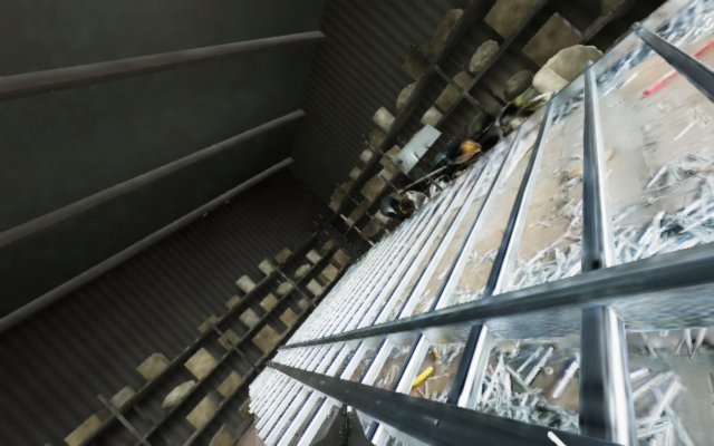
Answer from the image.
Checking: how far is point (406, 246) from my camera right now? A rough figure will do. Answer: Roughly 44 inches from the viewpoint.
Find the depth of point (645, 299). A rough figure will do. Answer: 7 inches, roughly.
Work out which of point (669, 57) and point (478, 370) is closer to the camera. Answer: Point (478, 370), I think.
